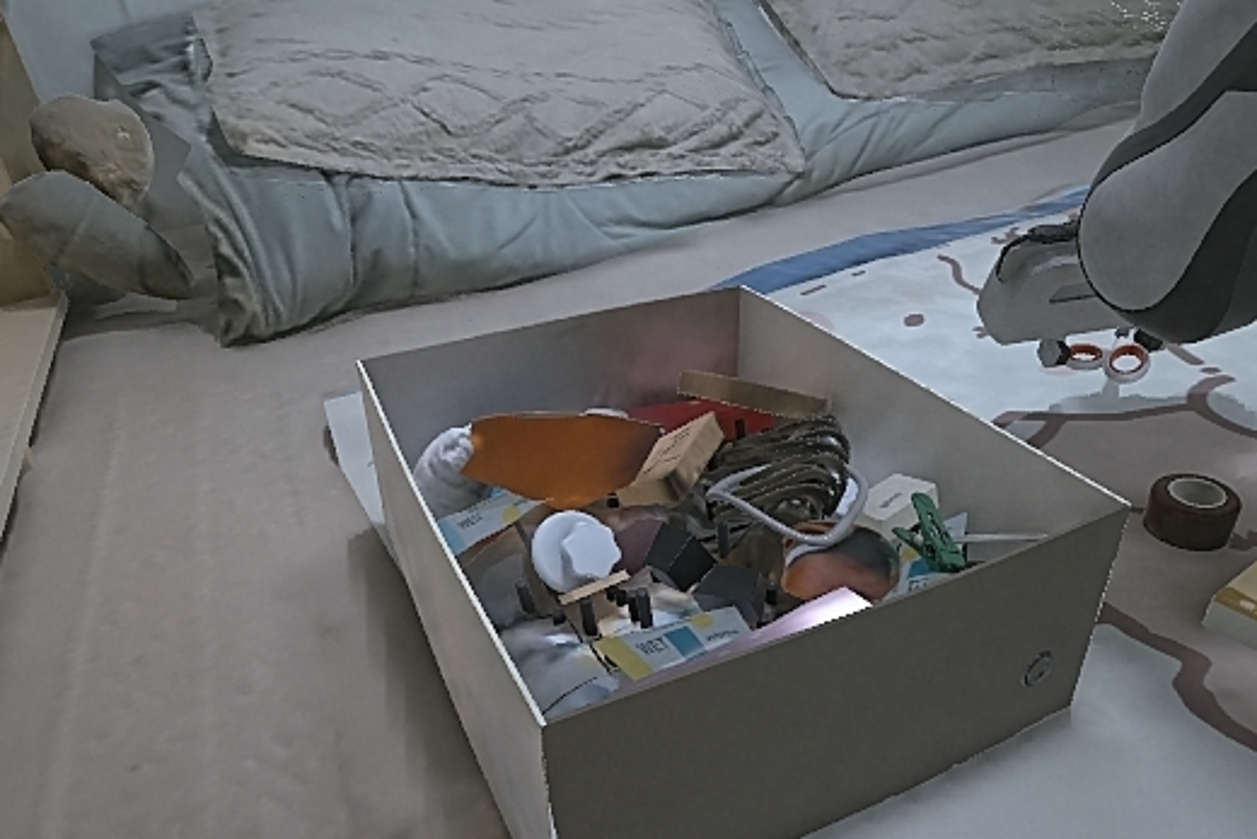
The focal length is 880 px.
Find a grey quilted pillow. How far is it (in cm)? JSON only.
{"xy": [284, 68], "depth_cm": 100.4}
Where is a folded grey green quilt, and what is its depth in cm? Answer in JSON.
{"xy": [274, 218], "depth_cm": 88.6}
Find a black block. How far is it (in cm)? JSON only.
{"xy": [673, 550], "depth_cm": 43.6}
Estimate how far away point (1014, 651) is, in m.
0.383
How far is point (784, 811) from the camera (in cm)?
35.5
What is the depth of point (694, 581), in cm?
44.1
